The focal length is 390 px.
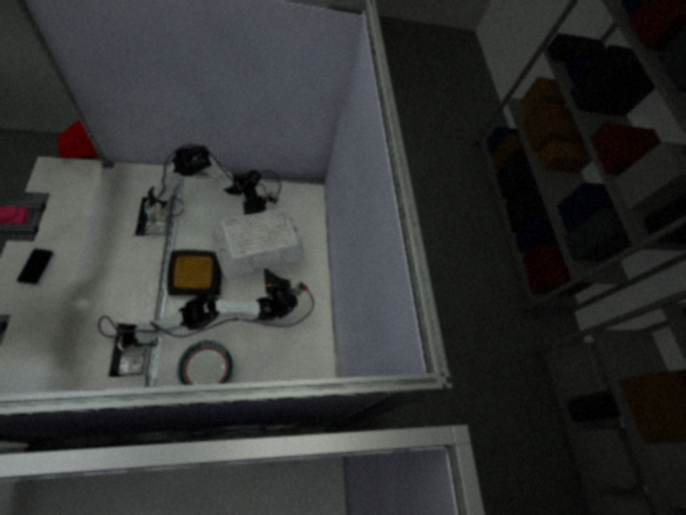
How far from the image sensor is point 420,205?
311.2 centimetres

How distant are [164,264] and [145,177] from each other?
0.48 metres

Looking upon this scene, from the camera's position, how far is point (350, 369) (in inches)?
55.84

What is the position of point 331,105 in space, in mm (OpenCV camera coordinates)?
(-49, -649, 1646)

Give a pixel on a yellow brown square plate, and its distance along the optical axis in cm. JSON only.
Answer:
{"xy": [192, 275], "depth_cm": 167.8}

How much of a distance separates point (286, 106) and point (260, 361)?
107.5cm

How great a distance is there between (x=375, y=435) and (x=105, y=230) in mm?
1600

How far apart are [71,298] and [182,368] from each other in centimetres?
55.0

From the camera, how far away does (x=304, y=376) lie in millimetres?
1595

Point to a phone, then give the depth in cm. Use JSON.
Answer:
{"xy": [39, 262], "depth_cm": 158.7}

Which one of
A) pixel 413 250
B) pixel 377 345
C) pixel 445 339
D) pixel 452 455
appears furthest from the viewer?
pixel 445 339

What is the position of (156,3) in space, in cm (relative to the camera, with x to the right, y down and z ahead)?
(-60.5, -82.2, 124.9)

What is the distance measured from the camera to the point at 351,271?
55.60 inches

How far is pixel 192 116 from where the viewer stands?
166.5 cm

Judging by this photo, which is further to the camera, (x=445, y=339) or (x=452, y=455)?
(x=445, y=339)

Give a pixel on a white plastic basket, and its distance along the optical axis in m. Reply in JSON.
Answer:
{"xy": [233, 270], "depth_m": 1.548}

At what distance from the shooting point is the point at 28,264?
1574 mm

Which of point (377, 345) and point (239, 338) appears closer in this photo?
point (377, 345)

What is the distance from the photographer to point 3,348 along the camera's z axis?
1431 millimetres

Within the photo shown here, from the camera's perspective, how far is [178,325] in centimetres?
134.4
